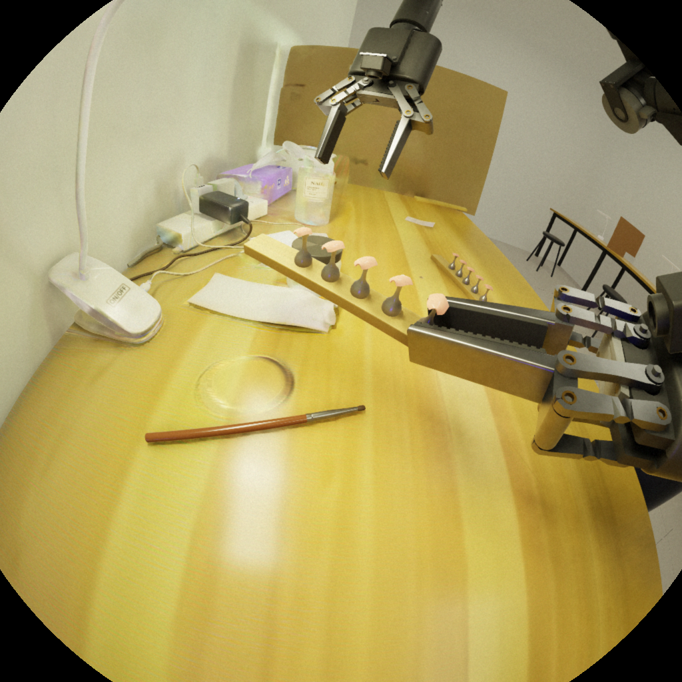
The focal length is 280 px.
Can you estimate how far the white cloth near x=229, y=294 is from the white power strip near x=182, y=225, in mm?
~167 mm
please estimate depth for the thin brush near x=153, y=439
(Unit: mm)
~144 mm
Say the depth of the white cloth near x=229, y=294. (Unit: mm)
~256 mm
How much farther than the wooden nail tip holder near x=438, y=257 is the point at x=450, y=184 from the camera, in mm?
~292 mm
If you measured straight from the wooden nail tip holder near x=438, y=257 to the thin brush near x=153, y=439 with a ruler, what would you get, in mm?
~415 mm
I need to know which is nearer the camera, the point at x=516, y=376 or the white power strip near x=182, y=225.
The point at x=516, y=376
